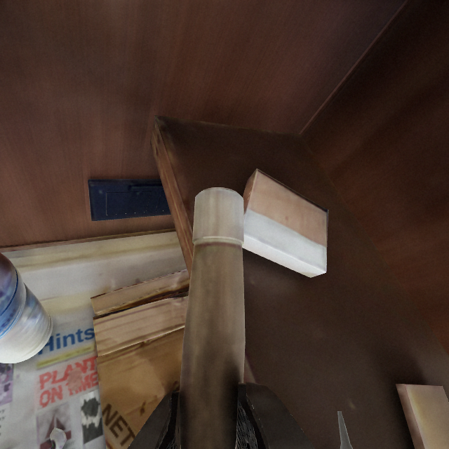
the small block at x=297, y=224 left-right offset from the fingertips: Right 60mm
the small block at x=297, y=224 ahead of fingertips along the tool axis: 97mm
